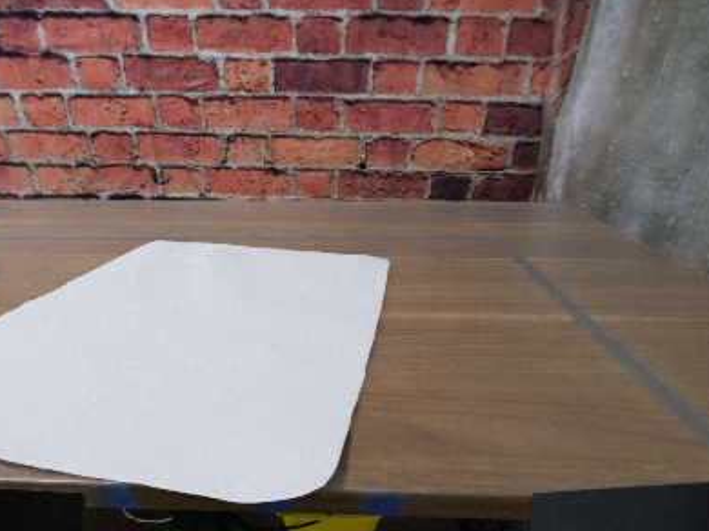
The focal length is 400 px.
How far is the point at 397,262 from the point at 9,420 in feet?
1.508

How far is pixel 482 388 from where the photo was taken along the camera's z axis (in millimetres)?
331

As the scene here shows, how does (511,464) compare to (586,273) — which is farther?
(586,273)

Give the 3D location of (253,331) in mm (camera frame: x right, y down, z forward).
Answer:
(-104, 69, 387)

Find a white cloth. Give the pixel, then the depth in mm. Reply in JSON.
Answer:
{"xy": [102, 386], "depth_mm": 303}

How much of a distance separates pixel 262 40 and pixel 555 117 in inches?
27.14

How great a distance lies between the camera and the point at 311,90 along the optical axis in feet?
2.720

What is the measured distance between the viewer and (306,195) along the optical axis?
91.2cm

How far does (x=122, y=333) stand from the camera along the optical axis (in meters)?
0.382

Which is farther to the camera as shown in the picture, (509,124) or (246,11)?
(509,124)

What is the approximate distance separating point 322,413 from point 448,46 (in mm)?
759

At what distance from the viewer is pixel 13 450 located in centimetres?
24.0

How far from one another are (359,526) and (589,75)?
3.847 ft

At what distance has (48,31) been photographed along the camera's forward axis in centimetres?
77.9

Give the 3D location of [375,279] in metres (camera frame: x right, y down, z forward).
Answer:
(0.024, 0.022, 0.520)

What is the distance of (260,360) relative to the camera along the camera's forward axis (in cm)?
34.7

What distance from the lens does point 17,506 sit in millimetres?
55

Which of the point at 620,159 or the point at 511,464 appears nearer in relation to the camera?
the point at 511,464
